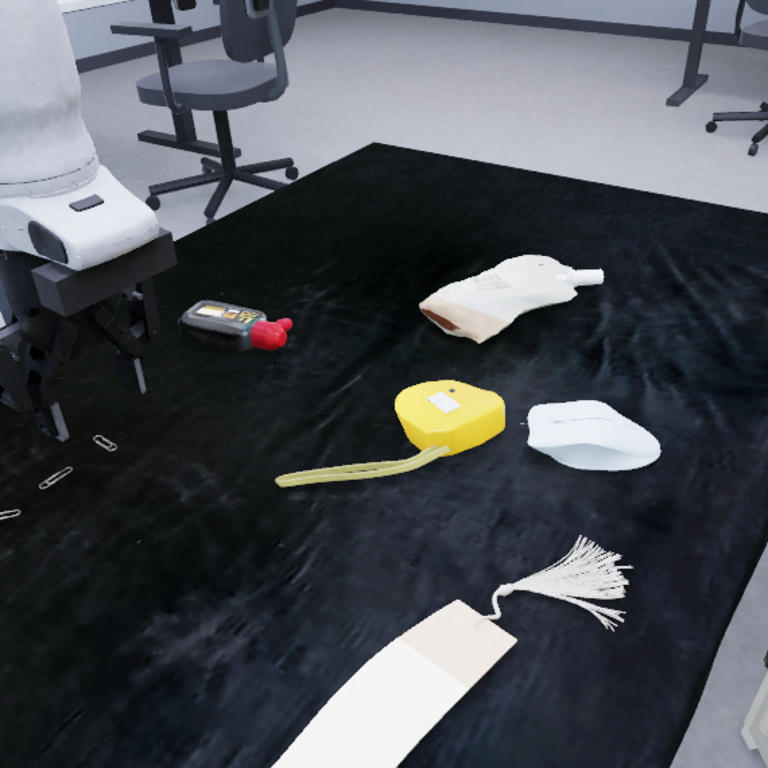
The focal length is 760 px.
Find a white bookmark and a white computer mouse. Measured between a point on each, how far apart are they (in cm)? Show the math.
White bookmark: at (361, 717), depth ≈ 43.4 cm
White computer mouse: at (550, 429), depth ≈ 61.5 cm
Difference across the image ≈ 20.6 cm
Depth difference = 61.5 - 43.4 = 18.1 cm
Total distance = √(difference across the image² + depth difference²) = √(20.6² + 18.1²) = 27.4 cm
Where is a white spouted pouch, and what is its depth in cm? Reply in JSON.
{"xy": [476, 306], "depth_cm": 77.0}
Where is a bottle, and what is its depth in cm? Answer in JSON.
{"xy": [218, 328], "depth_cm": 74.3}
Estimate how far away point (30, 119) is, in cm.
45.3
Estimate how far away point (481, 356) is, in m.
0.750
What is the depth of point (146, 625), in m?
0.492
